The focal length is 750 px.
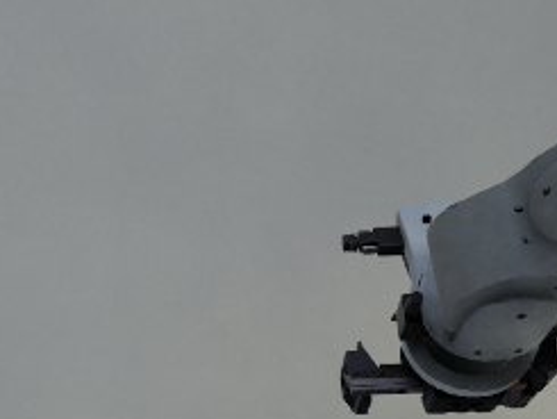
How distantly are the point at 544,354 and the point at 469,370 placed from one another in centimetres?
7.6

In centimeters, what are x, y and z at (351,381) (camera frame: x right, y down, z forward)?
(3.9, 9.3, 40.8)

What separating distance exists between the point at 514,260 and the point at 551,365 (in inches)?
5.89

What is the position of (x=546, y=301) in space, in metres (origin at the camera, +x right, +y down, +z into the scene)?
(0.105, 0.037, 0.310)

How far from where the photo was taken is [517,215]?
0.312m

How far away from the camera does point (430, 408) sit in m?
0.404

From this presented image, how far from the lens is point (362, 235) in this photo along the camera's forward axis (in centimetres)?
44.0

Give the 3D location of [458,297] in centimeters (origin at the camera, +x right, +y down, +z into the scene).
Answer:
(7.2, 3.6, 31.4)

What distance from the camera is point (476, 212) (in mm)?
323

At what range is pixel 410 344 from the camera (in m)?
0.386

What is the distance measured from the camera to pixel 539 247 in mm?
300

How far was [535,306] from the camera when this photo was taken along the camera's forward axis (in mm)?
310

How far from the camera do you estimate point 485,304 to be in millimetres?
319

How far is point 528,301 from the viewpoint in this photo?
1.012 feet
